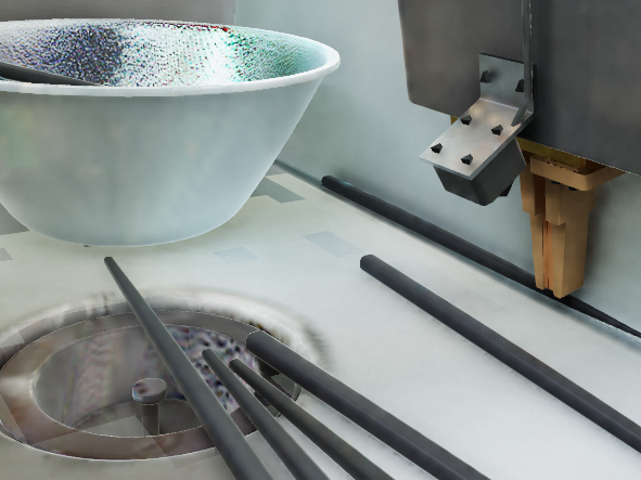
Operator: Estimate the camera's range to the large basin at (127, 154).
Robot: Approx. 36.0 centimetres
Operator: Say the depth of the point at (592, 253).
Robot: Approx. 35.7 centimetres
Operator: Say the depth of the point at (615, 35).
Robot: Approx. 26.5 centimetres
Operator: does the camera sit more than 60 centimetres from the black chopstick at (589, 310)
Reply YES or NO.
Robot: NO
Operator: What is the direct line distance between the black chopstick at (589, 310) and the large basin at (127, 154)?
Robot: Approx. 19.8 centimetres
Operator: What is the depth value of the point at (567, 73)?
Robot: Approx. 28.8 centimetres
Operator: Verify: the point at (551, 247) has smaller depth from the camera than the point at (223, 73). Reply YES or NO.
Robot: YES
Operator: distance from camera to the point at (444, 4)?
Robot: Approx. 32.8 centimetres
